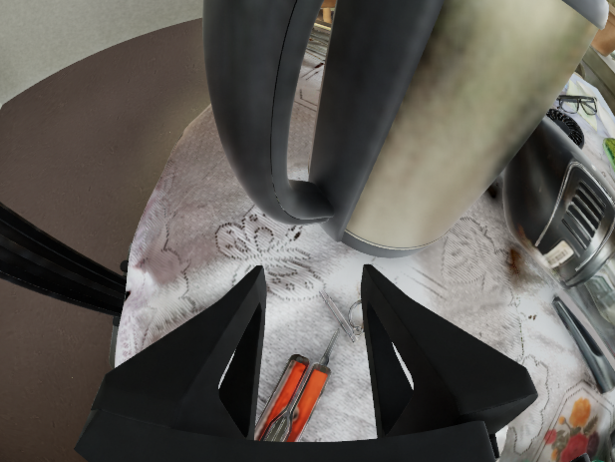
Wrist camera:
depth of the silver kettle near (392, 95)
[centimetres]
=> about 10.1 cm
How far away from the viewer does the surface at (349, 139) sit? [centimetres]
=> about 13.6 cm
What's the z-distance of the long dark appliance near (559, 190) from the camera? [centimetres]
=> about 17.1 cm
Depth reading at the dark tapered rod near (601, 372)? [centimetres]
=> about 17.2 cm
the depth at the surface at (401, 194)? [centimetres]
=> about 15.4 cm
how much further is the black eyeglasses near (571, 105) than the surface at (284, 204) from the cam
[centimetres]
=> about 21.1 cm
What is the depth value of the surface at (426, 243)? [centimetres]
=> about 21.5 cm
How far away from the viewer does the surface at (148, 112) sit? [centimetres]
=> about 138.3 cm
